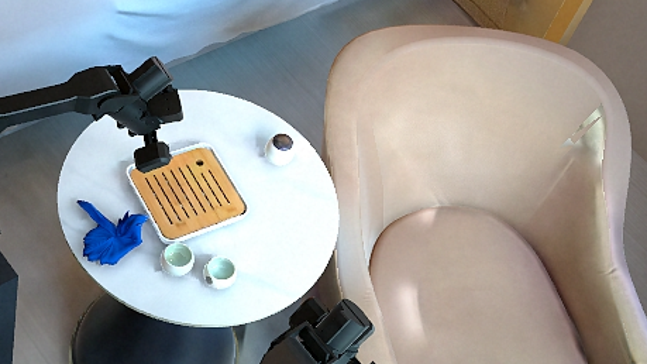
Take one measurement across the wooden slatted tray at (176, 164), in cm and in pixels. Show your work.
Physical size: about 18.7 cm
Edge pixels: (146, 206), (226, 177)
Size in pixels = sqrt((226 - 146)^2 + (206 - 177)^2) = 85 px
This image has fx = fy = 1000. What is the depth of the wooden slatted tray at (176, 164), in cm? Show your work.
Depth = focal length * physical size / size in pixels = 1000 * 18.7 / 85 = 220.0 cm
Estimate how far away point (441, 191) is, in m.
2.732
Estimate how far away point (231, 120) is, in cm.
231.3
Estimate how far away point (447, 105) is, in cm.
259.4
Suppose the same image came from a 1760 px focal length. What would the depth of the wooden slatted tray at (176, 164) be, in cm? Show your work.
Depth = focal length * physical size / size in pixels = 1760 * 18.7 / 85 = 387.2 cm
